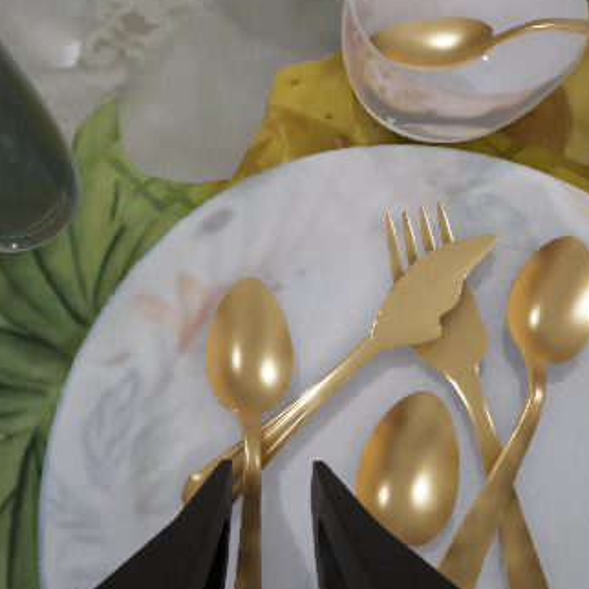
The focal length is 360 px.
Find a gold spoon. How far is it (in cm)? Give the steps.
Pixel: (538, 295)
Edges: (486, 555), (570, 236)
Size in pixels = sqrt((570 - 486)^2 + (555 - 236)^2) = 330 px
True size: about 12.7 cm
Distance = focal length * true size / size in pixels = 360 * 12.7 / 330 = 13.9 cm
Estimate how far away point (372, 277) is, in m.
0.16
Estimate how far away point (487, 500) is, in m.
0.12
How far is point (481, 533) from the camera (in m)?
0.12
